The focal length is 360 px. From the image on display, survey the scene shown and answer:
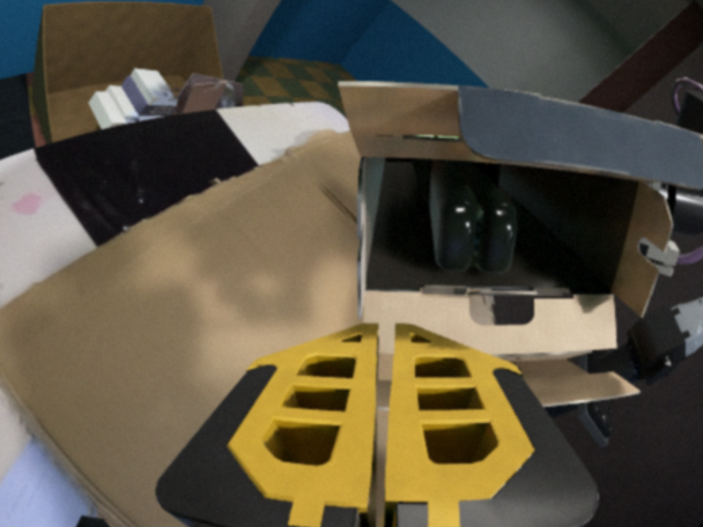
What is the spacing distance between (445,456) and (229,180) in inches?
20.04

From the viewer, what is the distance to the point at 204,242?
16.40 inches

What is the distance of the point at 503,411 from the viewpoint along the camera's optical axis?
0.049m

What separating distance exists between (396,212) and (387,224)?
2.8cm

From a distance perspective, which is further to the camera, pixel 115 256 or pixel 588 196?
pixel 115 256

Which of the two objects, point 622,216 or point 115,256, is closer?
point 622,216

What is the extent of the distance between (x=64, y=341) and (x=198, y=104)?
1395 millimetres

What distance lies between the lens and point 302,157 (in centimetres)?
63.5

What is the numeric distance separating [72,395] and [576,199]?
423mm

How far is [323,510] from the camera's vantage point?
3.3cm

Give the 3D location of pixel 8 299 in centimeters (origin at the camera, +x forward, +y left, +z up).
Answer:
(23.9, 34.8, -3.6)

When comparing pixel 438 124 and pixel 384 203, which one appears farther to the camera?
pixel 384 203

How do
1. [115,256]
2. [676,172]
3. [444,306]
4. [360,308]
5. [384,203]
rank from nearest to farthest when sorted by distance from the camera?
[676,172], [360,308], [444,306], [384,203], [115,256]

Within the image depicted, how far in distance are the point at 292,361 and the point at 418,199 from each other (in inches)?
9.40

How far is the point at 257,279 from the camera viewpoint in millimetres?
435

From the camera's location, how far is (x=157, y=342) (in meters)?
0.317

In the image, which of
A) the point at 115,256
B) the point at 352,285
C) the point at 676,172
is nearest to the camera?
the point at 676,172

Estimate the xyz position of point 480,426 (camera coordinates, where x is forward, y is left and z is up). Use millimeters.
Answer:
(48, -20, -25)

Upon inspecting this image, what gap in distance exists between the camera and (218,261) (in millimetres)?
414

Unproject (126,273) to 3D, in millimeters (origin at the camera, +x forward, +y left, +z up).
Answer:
(333, 245, -11)

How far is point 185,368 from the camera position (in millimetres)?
322

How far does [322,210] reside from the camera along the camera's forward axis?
585 millimetres

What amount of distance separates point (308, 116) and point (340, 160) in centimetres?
15.2
